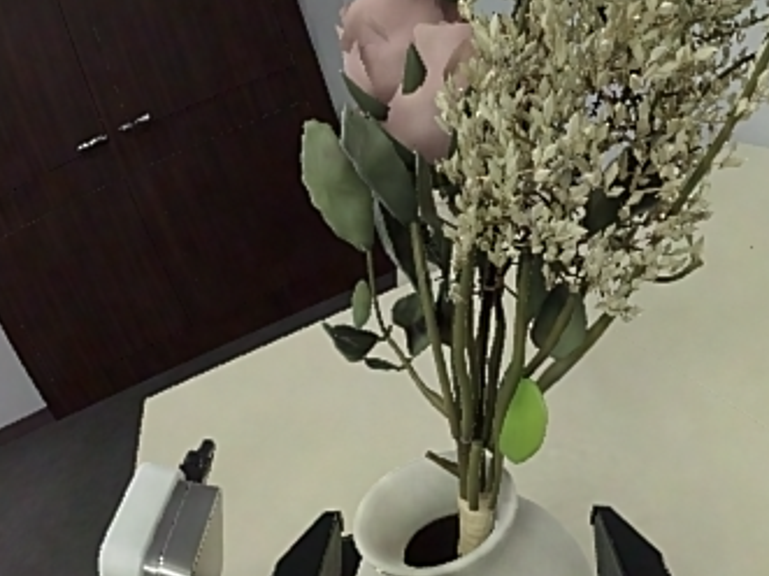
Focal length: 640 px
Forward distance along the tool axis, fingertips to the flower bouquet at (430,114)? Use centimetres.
6.9 centimetres

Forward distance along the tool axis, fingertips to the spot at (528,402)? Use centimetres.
2.7 centimetres

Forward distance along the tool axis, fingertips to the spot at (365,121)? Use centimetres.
6.2 centimetres

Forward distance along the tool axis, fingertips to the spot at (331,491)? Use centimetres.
18.4 centimetres

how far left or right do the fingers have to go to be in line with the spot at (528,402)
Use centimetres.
Right: 1.5 centimetres

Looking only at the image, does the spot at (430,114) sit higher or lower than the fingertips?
Higher

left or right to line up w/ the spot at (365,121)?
Left

